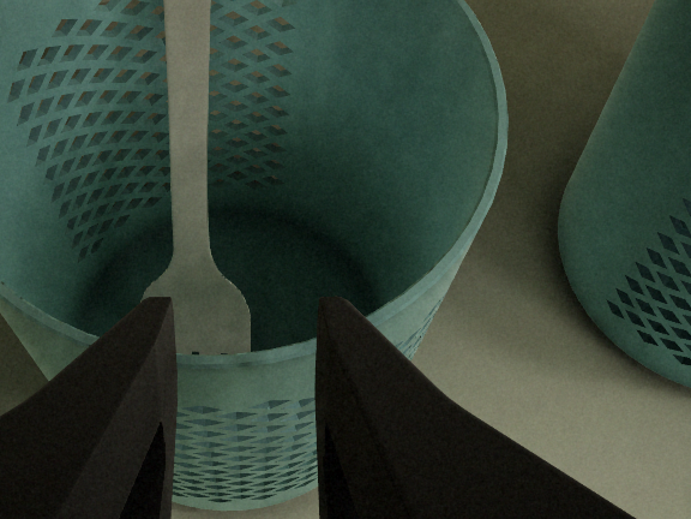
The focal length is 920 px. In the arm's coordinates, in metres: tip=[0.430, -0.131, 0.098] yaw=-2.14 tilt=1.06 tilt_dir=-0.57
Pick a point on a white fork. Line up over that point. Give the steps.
White fork: at (198, 303)
Going straight down, the gripper lands: below the picture
Offset right in the picture ≈ -0.012 m
Offset up in the picture ≈ 0.047 m
Picture right, in the arm's axes = (cos(yaw), sin(yaw)) = (cos(-2.14), sin(-2.14)) = (-0.539, -0.842)
Picture up, in the arm's axes = (-sin(yaw), cos(yaw)) = (0.842, -0.539)
Move = offset right · picture right + offset up · picture up = -0.012 · (-0.539, -0.842) + 0.047 · (0.842, -0.539) = (0.046, -0.015) m
Goal = tip + move = (0.430, -0.131) + (0.046, -0.015) = (0.476, -0.146) m
Length of the move = √(0.046² + (-0.015)²) = 0.048 m
Lined up before the move (within 0.02 m)? 0.048 ≥ 0.02, so no
